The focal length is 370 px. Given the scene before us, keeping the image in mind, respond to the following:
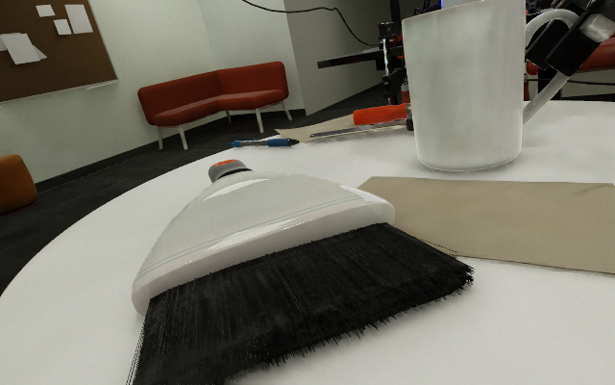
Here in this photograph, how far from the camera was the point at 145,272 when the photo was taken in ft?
0.624

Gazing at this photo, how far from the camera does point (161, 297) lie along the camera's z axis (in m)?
0.180

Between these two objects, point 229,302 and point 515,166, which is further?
point 515,166

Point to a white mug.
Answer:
(449,121)

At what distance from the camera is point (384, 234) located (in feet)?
0.665

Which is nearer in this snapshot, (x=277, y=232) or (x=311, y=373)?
(x=311, y=373)

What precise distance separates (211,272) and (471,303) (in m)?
0.123

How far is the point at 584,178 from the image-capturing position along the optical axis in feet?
0.829

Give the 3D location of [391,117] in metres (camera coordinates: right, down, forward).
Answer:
(0.122, -0.108, 0.541)

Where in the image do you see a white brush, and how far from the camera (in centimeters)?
(249, 236), 19.7 centimeters

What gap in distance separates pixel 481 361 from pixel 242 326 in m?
0.088

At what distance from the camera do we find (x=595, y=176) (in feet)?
0.828

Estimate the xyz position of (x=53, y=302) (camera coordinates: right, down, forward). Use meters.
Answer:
(-0.158, 0.068, 0.232)

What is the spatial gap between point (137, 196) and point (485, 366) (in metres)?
0.396

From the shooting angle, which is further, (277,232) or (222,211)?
(222,211)

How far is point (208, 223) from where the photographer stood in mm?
221

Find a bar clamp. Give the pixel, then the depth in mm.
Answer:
(393,114), 538 mm

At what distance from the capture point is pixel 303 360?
5.86 inches

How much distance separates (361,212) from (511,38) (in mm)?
173

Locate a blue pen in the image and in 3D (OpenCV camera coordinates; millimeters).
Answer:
(245, 143), at (-94, -73, 565)

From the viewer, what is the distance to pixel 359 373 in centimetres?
13.7
